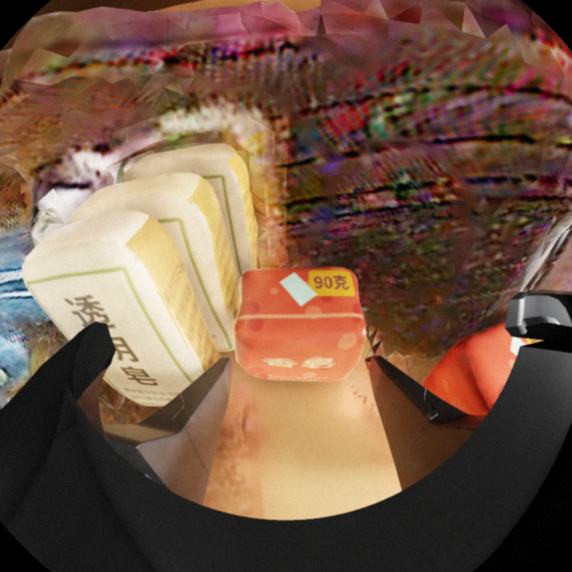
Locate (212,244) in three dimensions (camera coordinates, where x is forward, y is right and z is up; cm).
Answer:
(9.6, -2.9, 1.6)

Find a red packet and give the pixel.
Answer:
(319, 306)

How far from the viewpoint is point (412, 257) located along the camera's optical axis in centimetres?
12.7

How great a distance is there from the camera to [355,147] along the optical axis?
106mm

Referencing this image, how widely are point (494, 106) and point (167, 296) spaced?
5.09 inches

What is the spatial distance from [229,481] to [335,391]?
0.086 meters

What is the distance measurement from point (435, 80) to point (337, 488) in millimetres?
191

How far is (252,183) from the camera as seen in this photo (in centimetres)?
13.8

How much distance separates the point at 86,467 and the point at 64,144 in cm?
13.2

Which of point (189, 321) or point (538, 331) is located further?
point (189, 321)

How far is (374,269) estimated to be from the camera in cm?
14.9

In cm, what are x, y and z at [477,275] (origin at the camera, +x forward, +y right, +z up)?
(10.6, 9.8, 0.5)

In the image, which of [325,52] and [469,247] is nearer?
[325,52]

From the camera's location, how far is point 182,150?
116 mm

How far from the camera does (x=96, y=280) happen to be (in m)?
0.066

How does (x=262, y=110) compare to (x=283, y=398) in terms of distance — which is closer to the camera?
(x=262, y=110)

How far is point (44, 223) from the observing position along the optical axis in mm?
73

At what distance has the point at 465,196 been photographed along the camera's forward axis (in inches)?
3.43
